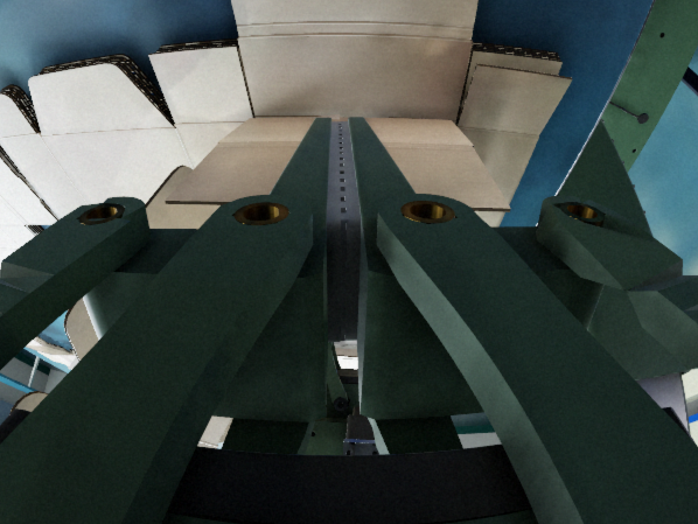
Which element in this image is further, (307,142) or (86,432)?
(307,142)

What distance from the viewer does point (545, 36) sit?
6.75 inches

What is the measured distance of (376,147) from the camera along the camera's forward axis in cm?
8.4

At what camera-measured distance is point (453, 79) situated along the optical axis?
0.187 meters

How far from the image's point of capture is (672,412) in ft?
0.079

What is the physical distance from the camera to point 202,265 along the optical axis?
3.4 cm

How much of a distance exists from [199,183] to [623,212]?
0.515 metres

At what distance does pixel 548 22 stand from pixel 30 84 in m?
0.299

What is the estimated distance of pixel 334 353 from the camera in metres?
0.312

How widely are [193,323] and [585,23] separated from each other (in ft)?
0.734

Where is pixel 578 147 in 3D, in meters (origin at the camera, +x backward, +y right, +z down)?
(-0.237, 0.152, -0.071)

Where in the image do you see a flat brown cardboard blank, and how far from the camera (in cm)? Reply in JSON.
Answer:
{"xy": [318, 51], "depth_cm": 17.7}

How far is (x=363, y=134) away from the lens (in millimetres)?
93

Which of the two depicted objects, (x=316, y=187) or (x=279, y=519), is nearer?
(x=279, y=519)

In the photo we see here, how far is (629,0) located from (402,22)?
0.122 metres

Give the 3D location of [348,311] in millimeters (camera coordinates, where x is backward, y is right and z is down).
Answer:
(-63, 0, 7)

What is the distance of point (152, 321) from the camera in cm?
2.7

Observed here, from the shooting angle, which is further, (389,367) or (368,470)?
(389,367)
